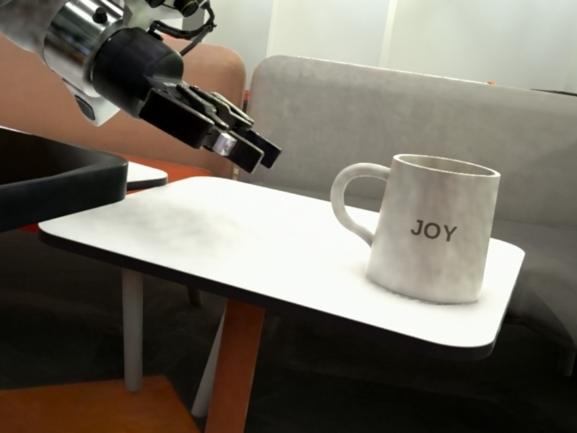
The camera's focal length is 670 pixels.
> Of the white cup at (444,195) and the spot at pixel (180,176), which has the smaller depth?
The white cup at (444,195).
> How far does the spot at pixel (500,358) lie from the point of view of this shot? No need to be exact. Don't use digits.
Two hundred six centimetres.
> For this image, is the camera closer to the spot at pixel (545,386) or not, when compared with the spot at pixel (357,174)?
Nope.
